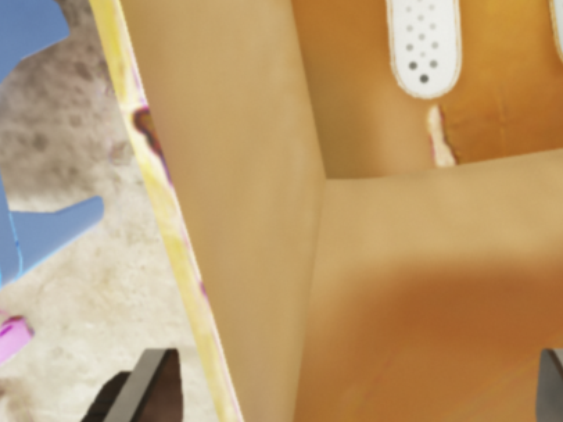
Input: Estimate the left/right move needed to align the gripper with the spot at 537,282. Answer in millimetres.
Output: Maybe 113 millimetres right.
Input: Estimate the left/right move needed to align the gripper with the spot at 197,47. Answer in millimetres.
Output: Maybe 61 millimetres left.
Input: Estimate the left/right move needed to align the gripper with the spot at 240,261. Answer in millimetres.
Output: Maybe 45 millimetres left.
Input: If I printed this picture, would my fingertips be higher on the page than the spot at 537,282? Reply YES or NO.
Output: NO.
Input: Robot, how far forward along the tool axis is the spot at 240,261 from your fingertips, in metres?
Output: About 0.090 metres, forward only.
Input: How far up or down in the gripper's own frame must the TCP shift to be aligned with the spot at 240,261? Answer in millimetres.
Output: The gripper should go 13 millimetres down.
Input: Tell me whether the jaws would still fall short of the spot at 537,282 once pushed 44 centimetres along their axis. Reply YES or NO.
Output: NO.
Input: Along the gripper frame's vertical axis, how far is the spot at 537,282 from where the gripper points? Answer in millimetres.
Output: Move 87 millimetres down.
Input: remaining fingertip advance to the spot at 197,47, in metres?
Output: 0.110 metres from the fingertips.
